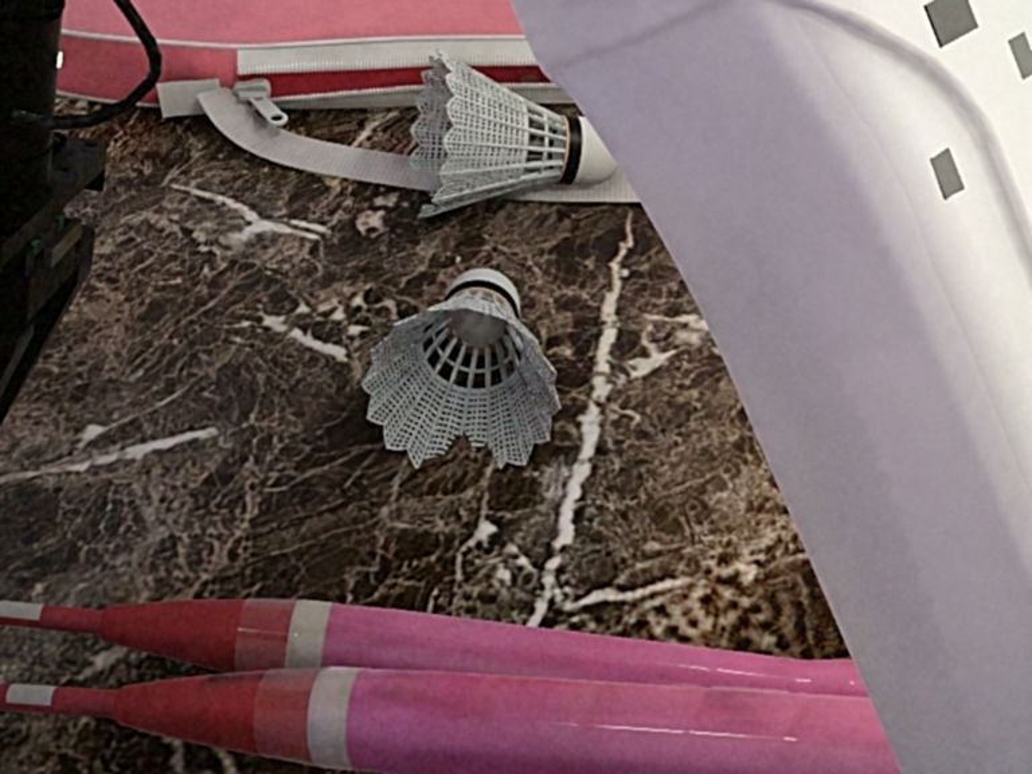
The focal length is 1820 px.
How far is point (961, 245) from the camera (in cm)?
21.0
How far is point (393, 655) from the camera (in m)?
0.489
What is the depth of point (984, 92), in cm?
21.0
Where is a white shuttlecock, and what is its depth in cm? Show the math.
Pixel: (488, 294)
Edge pixels: (383, 424), (539, 346)
Size in pixels = sqrt((539 - 383)^2 + (424 - 346)^2) = 174 px
Actual size: about 5.9 cm
Distance = focal length * actual size / size in pixels = 1820 * 5.9 / 174 = 61.7 cm
